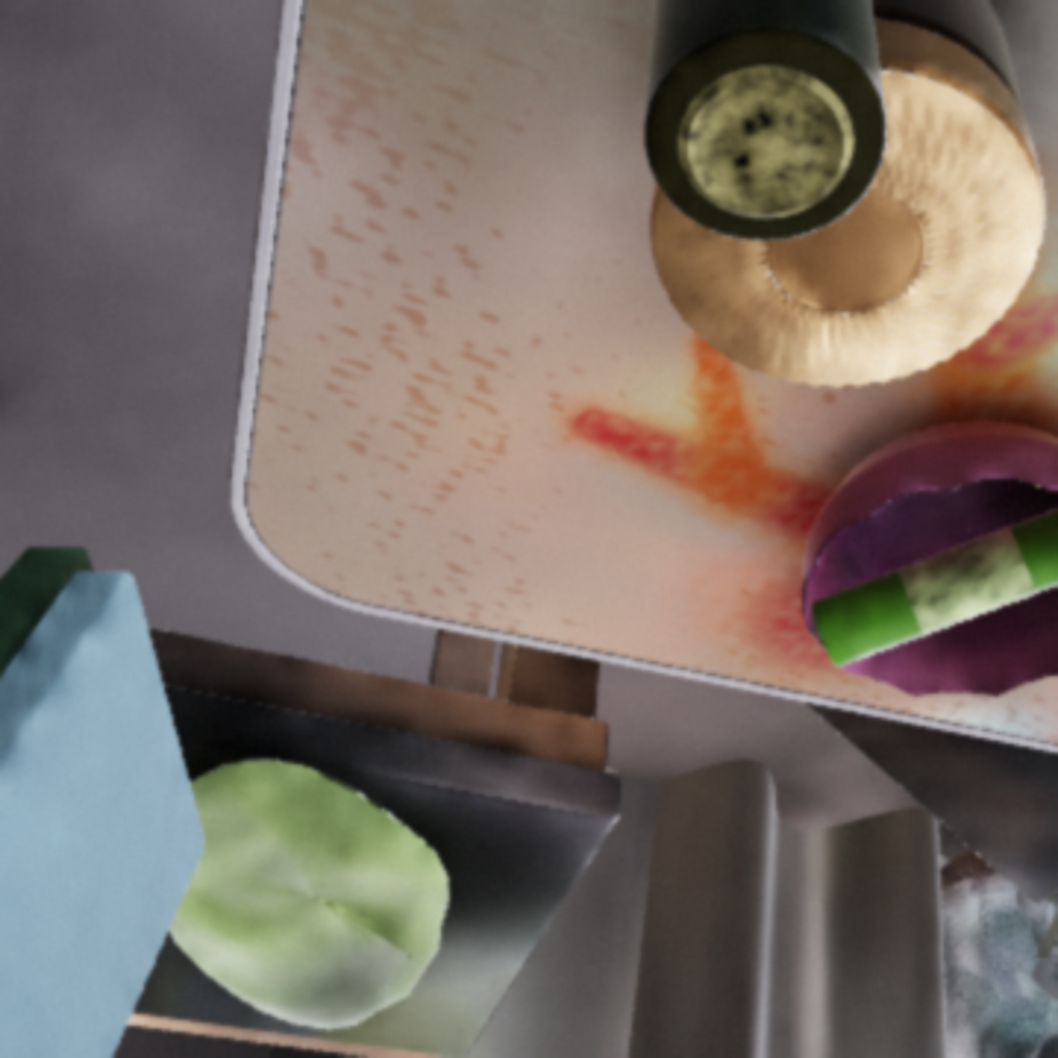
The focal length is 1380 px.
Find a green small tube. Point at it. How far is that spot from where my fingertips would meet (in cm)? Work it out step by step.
Where the fingertips would meet: at (848, 713), depth ≈ 8.7 cm
Green small tube: at (974, 583), depth ≈ 27.5 cm
Ahead = object depth - fingertip depth = 27.5 - 8.7 = 18.8 cm
Right of the fingertips ≈ 4.2 cm
Down from the fingertips ≈ -0.1 cm
Distance = √(ahead² + right² + down²) = √(18.8² + 4.2² + (-0.1)²) = 19.3 cm
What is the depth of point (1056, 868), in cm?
105.8
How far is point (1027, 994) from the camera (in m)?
1.207
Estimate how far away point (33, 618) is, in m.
0.076
